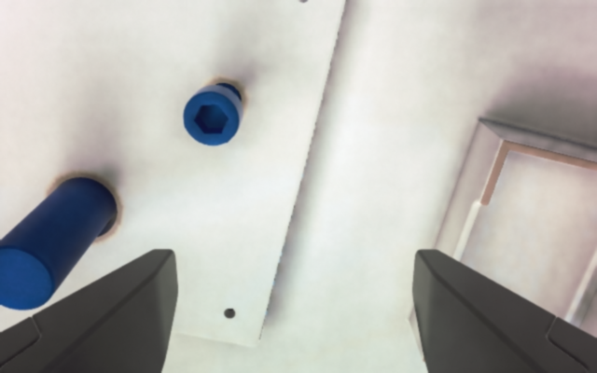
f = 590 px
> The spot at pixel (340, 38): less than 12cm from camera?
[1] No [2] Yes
[1] No
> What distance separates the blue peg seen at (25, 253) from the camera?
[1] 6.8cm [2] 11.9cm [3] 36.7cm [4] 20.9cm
[2] 11.9cm
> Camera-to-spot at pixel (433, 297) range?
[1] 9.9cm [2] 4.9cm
[1] 9.9cm
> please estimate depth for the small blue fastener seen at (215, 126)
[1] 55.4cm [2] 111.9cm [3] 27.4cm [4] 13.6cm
[4] 13.6cm
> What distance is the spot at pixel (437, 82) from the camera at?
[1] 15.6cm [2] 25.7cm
[1] 15.6cm
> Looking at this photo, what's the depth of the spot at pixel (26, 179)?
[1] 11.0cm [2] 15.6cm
[2] 15.6cm
